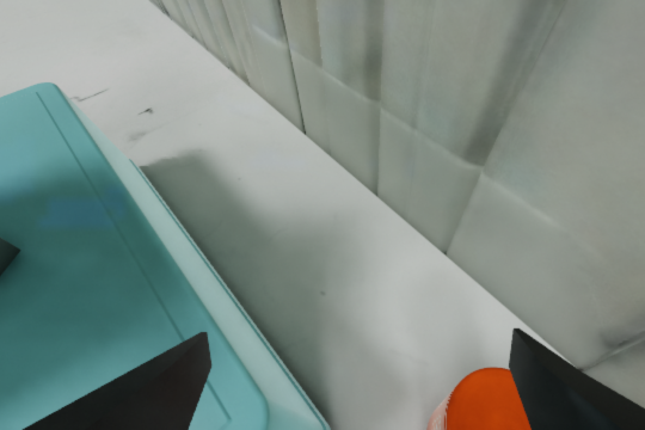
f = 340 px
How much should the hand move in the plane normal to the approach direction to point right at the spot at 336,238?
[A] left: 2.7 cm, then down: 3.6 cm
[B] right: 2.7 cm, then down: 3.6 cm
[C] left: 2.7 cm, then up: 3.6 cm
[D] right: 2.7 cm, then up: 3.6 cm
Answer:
A
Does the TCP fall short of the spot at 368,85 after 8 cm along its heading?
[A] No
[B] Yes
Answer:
B
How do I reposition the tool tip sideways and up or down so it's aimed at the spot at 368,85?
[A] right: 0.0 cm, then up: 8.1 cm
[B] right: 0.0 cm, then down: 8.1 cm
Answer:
A
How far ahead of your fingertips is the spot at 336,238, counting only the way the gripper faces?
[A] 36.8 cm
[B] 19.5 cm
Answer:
B
